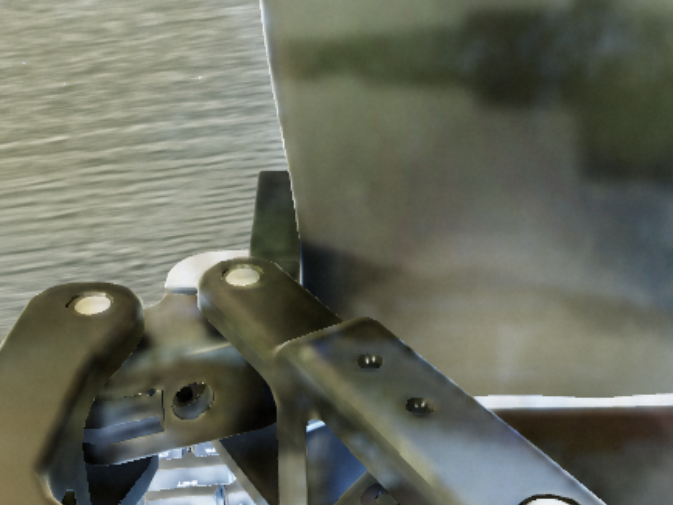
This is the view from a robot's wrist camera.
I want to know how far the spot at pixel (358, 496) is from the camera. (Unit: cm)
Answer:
8.7
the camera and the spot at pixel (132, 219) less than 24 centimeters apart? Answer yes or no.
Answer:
No
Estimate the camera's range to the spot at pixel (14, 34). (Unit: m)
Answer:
0.394
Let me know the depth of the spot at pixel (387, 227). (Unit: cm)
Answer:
12.9
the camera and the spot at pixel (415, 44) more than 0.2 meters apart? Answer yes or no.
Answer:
No
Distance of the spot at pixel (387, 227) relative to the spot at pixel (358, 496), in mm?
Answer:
51
